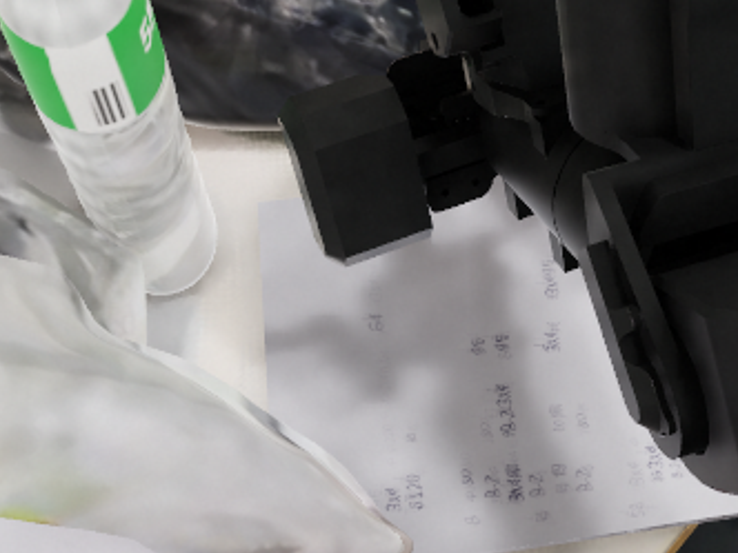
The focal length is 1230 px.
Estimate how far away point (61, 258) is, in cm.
49.9
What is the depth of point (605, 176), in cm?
31.0
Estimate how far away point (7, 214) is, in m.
0.504
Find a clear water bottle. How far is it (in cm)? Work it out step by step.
Pixel: (110, 63)
Endpoints: (44, 123), (173, 81)
Span in pixels = sqrt((173 - 44)^2 + (123 - 81)^2) = 136 px
Real span ≈ 5.0 cm
Depth = focal length * real span / span in pixels = 1230 * 5.0 / 136 = 45.2 cm
